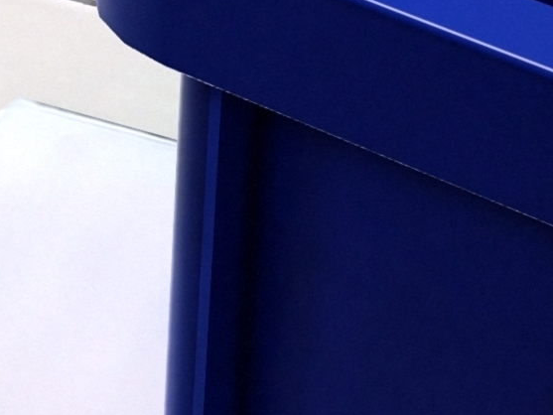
(1) How far back from the lens is the spot at <548, 295>, in centimeters? Roughly is fine.
Solution: about 54 cm
(2) How much extra depth does the spot at <26, 84> have over the spot at <34, 279>, in centimeters? Roughly is fine.
Solution: about 15 cm
(3) For this photo, is the spot at <59, 249> or the spot at <495, 255> closer to the camera?
Solution: the spot at <495, 255>
